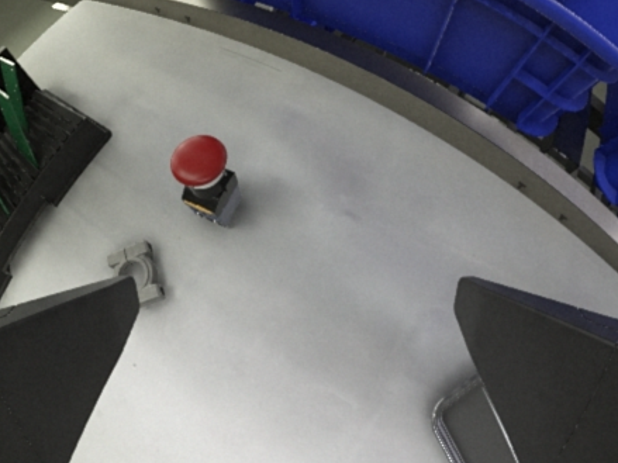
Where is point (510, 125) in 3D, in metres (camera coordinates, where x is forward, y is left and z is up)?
(0.888, -0.609, 0.324)

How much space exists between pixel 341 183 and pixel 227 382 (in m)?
0.181

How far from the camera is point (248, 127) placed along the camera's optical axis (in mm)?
300

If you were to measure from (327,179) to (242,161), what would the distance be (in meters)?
0.074

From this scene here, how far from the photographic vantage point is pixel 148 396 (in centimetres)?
22.1

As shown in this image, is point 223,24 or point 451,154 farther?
point 223,24

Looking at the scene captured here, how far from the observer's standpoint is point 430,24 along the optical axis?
0.776ft

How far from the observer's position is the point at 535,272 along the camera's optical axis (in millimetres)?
266

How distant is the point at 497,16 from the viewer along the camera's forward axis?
0.187 metres

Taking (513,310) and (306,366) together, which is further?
(306,366)

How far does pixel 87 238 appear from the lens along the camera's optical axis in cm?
25.9

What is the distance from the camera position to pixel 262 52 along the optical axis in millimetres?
333

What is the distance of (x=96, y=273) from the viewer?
0.250 m

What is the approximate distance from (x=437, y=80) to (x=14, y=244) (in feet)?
3.626

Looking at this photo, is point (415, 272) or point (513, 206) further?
point (513, 206)

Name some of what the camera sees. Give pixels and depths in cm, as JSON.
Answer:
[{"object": "green circuit board", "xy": [30, 155], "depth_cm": 23.8}]

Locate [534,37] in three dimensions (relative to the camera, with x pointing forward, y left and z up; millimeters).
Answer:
(182, -160, 140)

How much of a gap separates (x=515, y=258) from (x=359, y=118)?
0.192m
